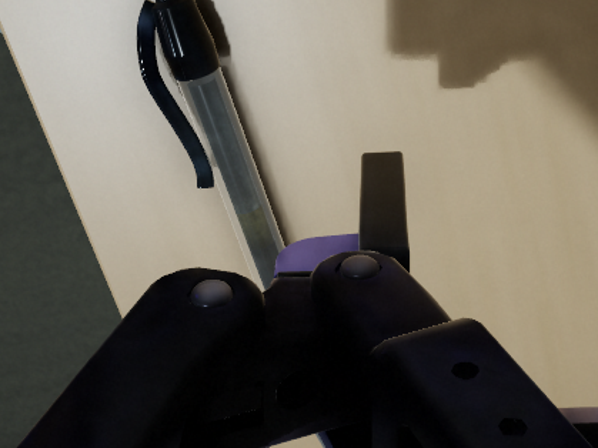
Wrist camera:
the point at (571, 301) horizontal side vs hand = Right.
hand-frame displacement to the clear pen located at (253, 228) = Left by 6.0 cm, down by 2.8 cm and forward by 4.0 cm.
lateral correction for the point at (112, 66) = Left.
